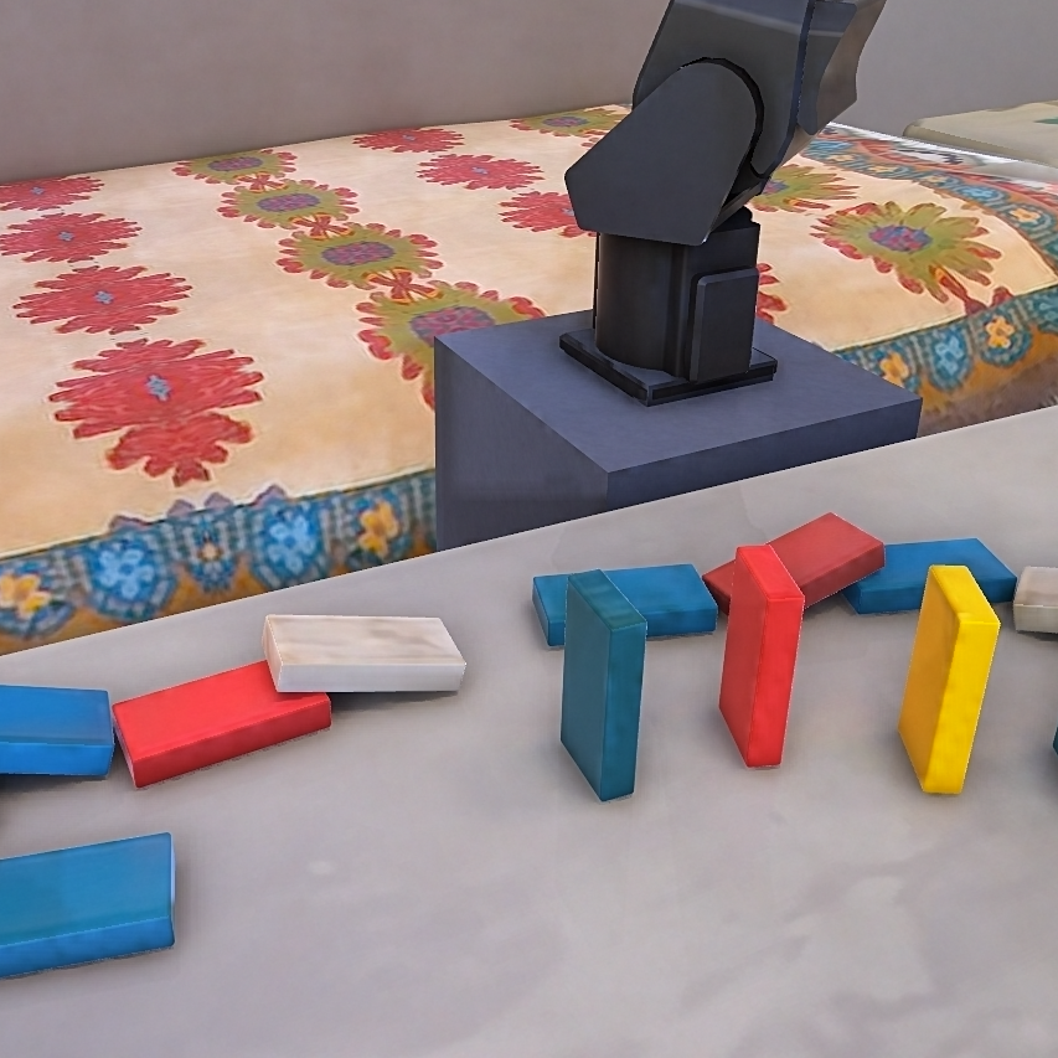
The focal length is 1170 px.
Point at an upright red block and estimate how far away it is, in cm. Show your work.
Pixel: (775, 607)
Opposite edges: (748, 767), (773, 549)
Size in the image = sqrt((773 - 748)^2 + (767 - 549)^2) = 219 px
Real size ≈ 4.8 cm
Distance = focal length * real size / size in the image = 1170 * 4.8 / 219 = 25.6 cm
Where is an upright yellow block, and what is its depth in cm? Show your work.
Pixel: (928, 696)
Opposite edges: (925, 792), (969, 570)
Size in the image = sqrt((969 - 925)^2 + (792 - 570)^2) = 226 px
Real size ≈ 4.8 cm
Distance = focal length * real size / size in the image = 1170 * 4.8 / 226 = 24.8 cm
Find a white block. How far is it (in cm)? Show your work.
Pixel: (423, 654)
Opposite edges: (265, 653), (459, 653)
Size in the image = 459 - 265 = 194 px
Real size ≈ 4.5 cm
Distance = focal length * real size / size in the image = 1170 * 4.5 / 194 = 27.1 cm
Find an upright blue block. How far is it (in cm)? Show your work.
Pixel: (603, 754)
Opposite edges: (598, 797), (608, 578)
Size in the image = sqrt((608 - 598)^2 + (797 - 578)^2) = 219 px
Real size ≈ 4.6 cm
Distance = focal length * real size / size in the image = 1170 * 4.6 / 219 = 24.6 cm
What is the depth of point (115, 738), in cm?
26.2
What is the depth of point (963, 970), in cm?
20.8
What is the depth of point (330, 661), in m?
0.261
